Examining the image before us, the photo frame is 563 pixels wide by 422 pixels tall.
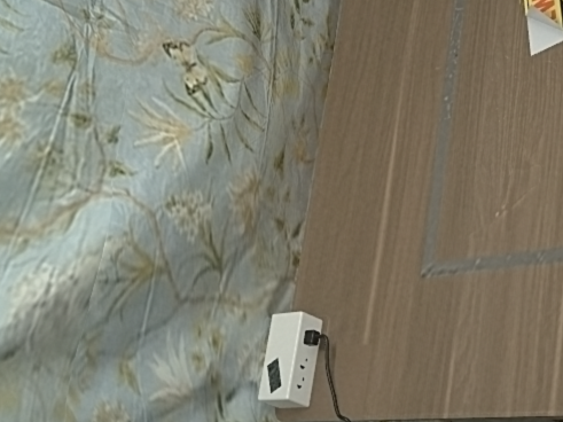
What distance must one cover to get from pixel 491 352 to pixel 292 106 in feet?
1.882

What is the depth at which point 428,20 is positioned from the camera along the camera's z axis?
7.272 ft

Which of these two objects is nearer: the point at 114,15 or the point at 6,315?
the point at 6,315

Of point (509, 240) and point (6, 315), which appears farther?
point (509, 240)

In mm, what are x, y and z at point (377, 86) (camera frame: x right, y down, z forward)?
(156, -202, 2248)

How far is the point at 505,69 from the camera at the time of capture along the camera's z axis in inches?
80.97

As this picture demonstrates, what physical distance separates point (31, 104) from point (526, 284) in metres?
0.712

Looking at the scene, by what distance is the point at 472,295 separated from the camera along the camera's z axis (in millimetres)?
1950

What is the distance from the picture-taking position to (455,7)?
2.180 metres

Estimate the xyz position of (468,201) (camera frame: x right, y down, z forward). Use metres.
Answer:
(0.271, -0.014, 2.018)

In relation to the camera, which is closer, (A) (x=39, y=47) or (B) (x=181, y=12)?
(A) (x=39, y=47)

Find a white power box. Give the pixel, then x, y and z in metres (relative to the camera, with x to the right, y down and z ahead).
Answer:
(291, 382), at (0.015, 0.256, 2.083)

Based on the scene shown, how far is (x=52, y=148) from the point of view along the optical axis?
186.2 centimetres

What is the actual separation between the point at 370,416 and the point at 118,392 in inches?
14.70

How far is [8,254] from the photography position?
1.781m

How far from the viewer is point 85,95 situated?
1.921 m

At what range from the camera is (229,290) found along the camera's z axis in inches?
82.21

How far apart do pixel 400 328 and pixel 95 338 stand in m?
0.455
